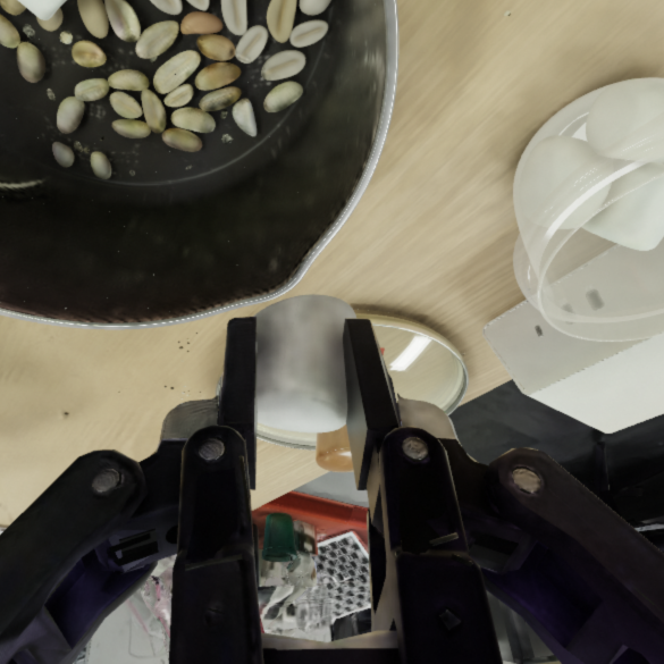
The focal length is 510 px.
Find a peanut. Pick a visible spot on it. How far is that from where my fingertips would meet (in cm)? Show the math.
Where the fingertips would meet: pixel (299, 344), depth ≈ 13.7 cm
Peanut: pixel (161, 38), depth ≈ 17.3 cm
Ahead = object depth − fingertip depth = 17.3 − 13.7 = 3.6 cm
Right of the fingertips ≈ -4.5 cm
Down from the fingertips ≈ -10.1 cm
Total distance = √(ahead² + right² + down²) = √(3.6² + (-4.5)² + (-10.1)²) = 11.6 cm
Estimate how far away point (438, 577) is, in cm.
7.0
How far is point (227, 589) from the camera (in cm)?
6.9
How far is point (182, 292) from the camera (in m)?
0.182
